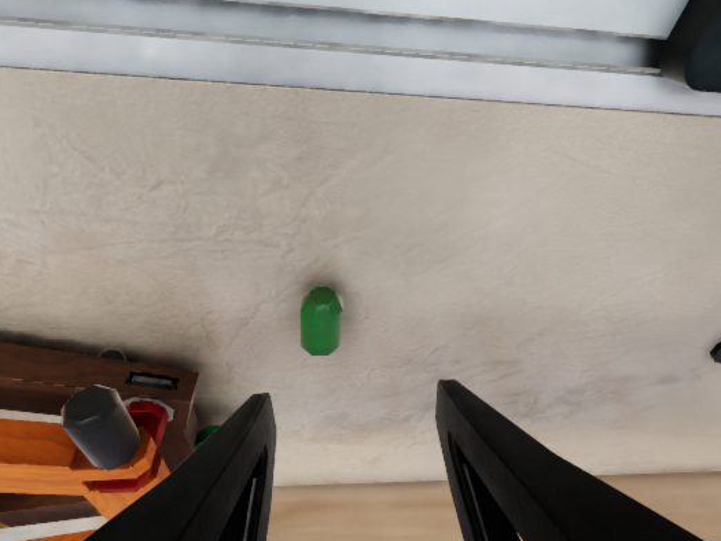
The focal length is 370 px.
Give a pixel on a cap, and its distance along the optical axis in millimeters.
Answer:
[330, 312], 143 millimeters

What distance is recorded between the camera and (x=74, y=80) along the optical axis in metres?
0.099

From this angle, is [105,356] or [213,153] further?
[105,356]

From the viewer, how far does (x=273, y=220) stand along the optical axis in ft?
0.435

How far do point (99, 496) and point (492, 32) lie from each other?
0.218m

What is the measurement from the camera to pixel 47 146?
0.356 ft

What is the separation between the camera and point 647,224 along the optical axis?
5.91 inches

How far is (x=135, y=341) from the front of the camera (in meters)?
0.166

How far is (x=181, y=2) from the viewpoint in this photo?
0.324ft

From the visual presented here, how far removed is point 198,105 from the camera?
10.6cm

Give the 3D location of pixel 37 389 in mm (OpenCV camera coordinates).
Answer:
(-132, 49, 144)

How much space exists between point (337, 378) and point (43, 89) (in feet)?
0.541

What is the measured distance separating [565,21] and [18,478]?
0.751ft

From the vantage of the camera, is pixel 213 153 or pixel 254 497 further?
pixel 213 153

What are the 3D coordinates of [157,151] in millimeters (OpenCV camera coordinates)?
(-63, -37, 113)

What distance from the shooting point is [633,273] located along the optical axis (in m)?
0.167

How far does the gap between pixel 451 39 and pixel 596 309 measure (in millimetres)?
139
